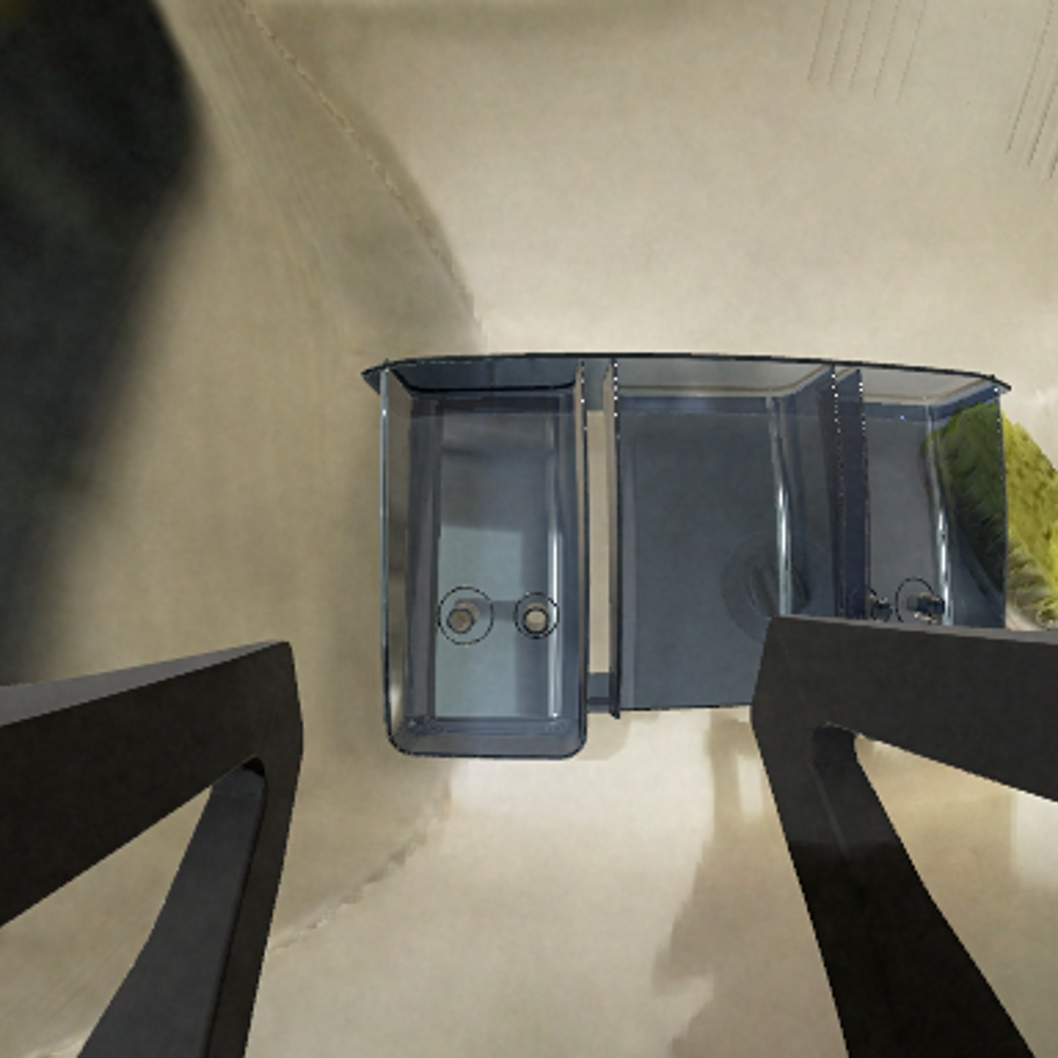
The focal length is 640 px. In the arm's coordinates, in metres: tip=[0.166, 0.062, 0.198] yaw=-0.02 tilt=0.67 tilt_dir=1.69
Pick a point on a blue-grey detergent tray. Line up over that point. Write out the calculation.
Blue-grey detergent tray: at (819, 480)
Going straight down, the gripper lands at: (539, 738)
Offset right in the image ≈ 0.111 m
Offset up in the image ≈ 0.086 m
Image right, in the arm's axes = (cos(yaw), sin(yaw)) = (cos(-0.02), sin(-0.02)) = (1.000, -0.020)
Image up, in the arm's axes = (-sin(yaw), cos(yaw)) = (0.020, 1.000)
Move = offset right × image right + offset up × image up = 0.111 × (1.000, -0.020) + 0.086 × (0.020, 1.000) = (0.113, 0.084) m
Target = tip + move = (0.166, 0.062) + (0.113, 0.084) = (0.279, 0.146) m
Distance to move = √(0.113² + 0.084²) = 0.141 m
Lined up already (within 0.02 m)? 0.141 ≥ 0.02, so no
